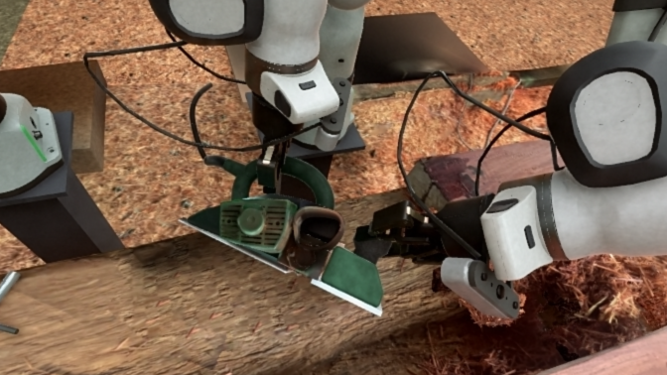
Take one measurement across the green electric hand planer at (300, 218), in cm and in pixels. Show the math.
Actual size ≈ 16.0 cm
Edge pixels: (277, 268), (322, 174)
Apparent size = sqrt((322 - 277)^2 + (268 - 174)^2) = 104 px
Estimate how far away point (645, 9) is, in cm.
32.4
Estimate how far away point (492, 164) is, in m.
0.673
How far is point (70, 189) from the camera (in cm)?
78.3
